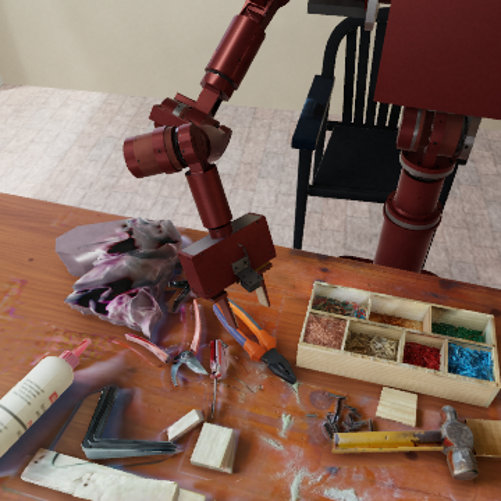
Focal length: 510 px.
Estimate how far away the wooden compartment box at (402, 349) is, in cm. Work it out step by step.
Physical size ≈ 15.5 cm
Edge pixels: (395, 386), (412, 299)
Size in pixels = sqrt((412 - 395)^2 + (386 - 299)^2) = 89 px
Depth = focal length * physical size / size in pixels = 510 * 15.5 / 89 = 88.8 cm
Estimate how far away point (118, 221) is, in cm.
98.1
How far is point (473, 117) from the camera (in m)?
1.023
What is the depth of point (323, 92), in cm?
187.5
